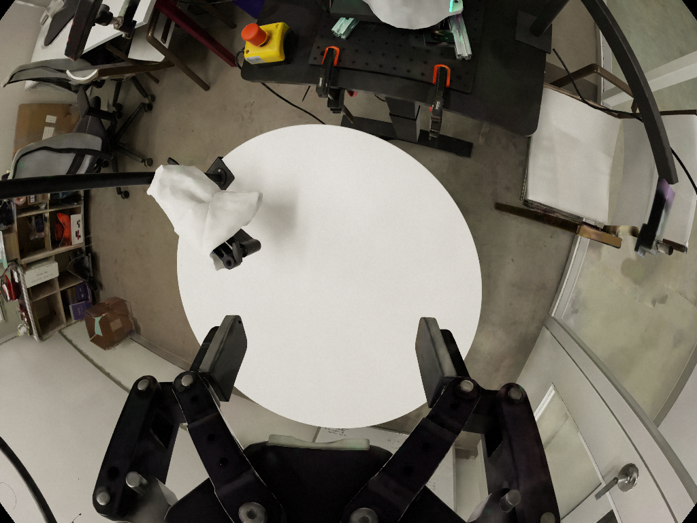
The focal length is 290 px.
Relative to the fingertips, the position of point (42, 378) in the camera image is lower.
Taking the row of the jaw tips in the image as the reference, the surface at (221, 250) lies above it.
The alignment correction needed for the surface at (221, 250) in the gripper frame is 8.6 inches left and 5.0 inches down.
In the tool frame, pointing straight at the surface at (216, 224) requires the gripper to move down.
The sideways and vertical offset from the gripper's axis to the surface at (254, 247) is 6.6 inches left and 5.6 inches down.
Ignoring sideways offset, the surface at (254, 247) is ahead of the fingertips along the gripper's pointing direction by 14.3 inches.
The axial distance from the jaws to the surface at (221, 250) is 12.7 inches.
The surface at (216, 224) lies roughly 16.6 inches from the fingertips.
